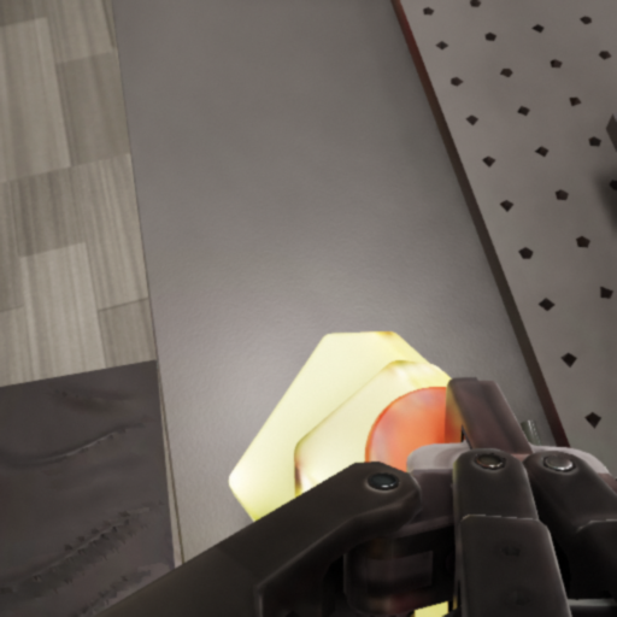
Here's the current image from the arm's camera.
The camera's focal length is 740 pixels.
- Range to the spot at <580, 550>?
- Around 102 millimeters
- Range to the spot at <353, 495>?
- Around 114 millimeters
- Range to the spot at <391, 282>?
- Around 328 millimeters
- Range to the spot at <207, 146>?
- Around 368 millimeters
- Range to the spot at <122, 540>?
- Around 1135 millimeters
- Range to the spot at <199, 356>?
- Around 315 millimeters
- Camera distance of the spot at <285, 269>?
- Around 334 millimeters
